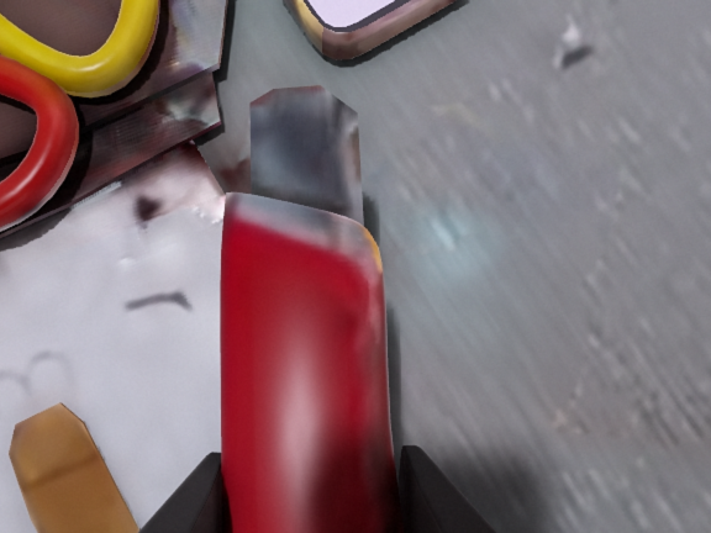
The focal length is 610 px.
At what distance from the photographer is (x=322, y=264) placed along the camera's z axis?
0.358 feet

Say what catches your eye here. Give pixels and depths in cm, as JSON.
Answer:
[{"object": "large scissors", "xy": [47, 72], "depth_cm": 15.6}, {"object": "red utility knife", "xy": [330, 286], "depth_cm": 10.8}]

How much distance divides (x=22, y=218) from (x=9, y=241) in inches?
0.51

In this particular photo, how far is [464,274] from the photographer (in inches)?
6.52

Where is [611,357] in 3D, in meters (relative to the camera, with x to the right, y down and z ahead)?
(0.065, 0.023, 0.161)

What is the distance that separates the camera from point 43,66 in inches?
6.13

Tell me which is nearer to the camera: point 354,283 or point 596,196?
point 354,283

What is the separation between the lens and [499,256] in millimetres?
167

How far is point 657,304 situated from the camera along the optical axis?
0.16m

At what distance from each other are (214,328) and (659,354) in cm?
11.5

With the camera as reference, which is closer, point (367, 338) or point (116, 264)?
point (367, 338)

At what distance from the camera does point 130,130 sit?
0.553ft

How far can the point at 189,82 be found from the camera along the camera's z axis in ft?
0.56

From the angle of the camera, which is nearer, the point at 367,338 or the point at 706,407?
the point at 367,338

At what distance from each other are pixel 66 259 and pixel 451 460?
4.56 inches

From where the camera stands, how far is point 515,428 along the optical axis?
0.16 m

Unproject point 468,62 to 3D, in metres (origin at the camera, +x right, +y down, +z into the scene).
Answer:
(0.032, -0.059, 0.179)

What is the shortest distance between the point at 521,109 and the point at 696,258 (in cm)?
6.1
